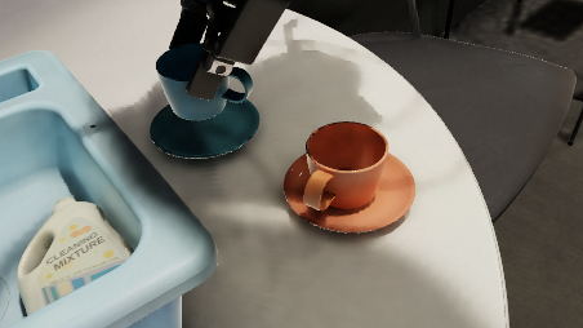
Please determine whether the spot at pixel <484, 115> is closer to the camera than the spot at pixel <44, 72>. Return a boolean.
false

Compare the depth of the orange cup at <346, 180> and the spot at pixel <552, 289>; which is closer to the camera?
orange cup at <346, 180>

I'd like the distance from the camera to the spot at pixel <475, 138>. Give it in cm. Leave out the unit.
90.0

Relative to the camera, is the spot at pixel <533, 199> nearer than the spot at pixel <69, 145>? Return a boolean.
false

